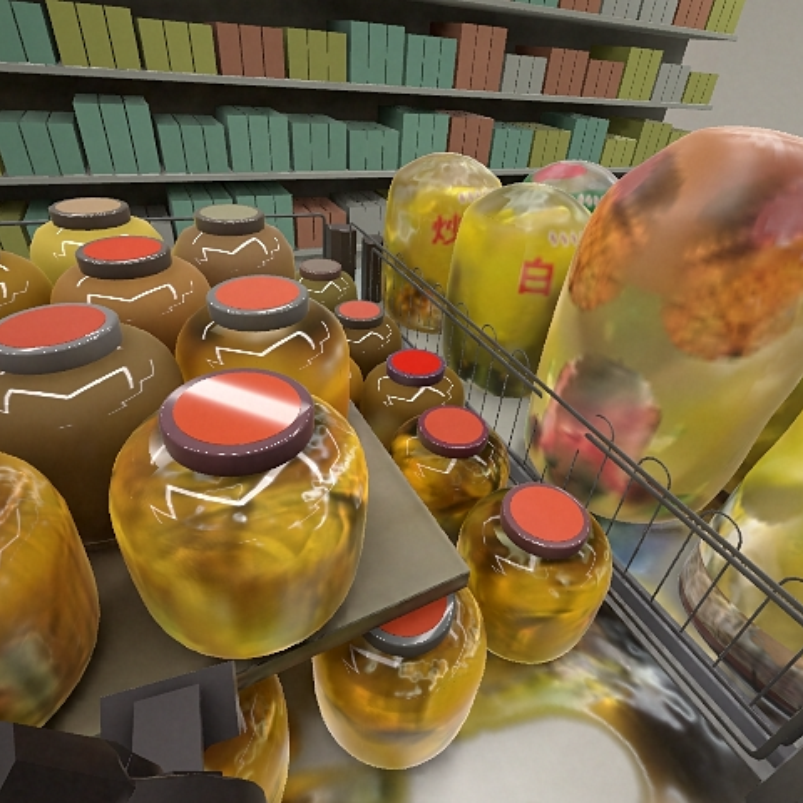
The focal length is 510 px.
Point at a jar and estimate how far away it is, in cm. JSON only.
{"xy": [218, 557], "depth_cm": 22.0}
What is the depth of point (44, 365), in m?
0.28
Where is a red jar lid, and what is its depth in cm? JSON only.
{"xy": [246, 432], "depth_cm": 23.5}
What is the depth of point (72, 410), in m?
0.28
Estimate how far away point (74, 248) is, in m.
0.47
